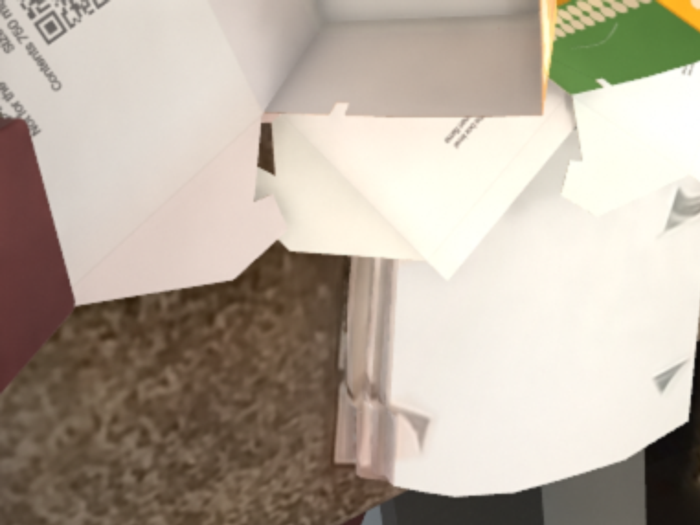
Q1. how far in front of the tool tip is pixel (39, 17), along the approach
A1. About 16.8 cm along the axis.

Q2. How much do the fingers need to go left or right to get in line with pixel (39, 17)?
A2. Just about 12.9 cm left.

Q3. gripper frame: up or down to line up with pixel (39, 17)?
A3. It's down in the gripper's frame.

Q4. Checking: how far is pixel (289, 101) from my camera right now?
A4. The depth is 32.0 cm.

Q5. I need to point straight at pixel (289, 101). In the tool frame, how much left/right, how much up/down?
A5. Move 7.6 cm left and 5.9 cm down.

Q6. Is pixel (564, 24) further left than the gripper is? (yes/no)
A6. no

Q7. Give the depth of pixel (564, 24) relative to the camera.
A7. Depth: 36.5 cm.

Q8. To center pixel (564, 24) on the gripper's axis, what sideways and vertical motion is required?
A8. Go 3.7 cm right and 4.2 cm down.

